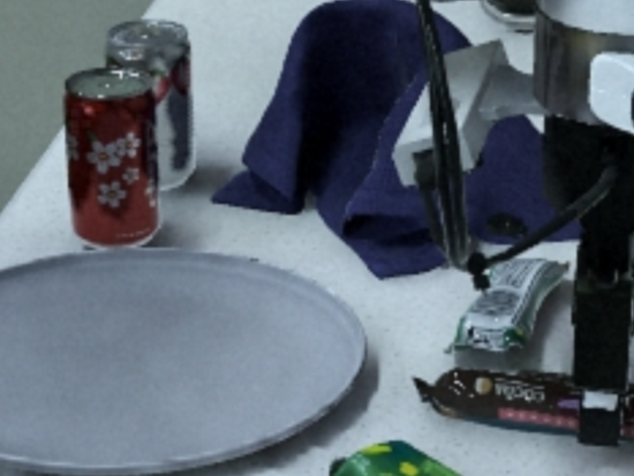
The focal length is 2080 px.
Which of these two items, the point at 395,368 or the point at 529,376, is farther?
the point at 395,368

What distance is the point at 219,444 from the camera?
42.56 inches

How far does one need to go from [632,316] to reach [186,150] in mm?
474

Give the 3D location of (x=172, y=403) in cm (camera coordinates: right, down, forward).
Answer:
(-7.7, 8.9, 112.0)

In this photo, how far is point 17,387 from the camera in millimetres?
1140

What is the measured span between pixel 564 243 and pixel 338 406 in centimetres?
25.8

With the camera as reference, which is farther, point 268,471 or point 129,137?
point 129,137

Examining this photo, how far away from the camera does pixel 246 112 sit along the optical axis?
1539 mm

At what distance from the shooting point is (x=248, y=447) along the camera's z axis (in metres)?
1.051

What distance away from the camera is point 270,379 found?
3.764 feet

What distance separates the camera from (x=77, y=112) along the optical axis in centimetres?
127.6

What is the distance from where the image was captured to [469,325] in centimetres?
116.5

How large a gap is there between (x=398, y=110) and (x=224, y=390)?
0.907 feet

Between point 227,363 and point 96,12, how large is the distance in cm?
182.5

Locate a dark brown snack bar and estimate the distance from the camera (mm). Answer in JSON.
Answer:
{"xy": [551, 401], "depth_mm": 1082}

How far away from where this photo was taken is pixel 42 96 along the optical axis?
2993 millimetres

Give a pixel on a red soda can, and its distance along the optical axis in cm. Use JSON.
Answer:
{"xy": [115, 178], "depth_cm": 128.7}

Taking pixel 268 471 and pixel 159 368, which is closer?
pixel 268 471

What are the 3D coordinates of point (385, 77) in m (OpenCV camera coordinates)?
(0.046, -0.109, 1.411)

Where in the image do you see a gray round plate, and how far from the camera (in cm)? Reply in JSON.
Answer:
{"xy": [53, 333], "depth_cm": 120.1}
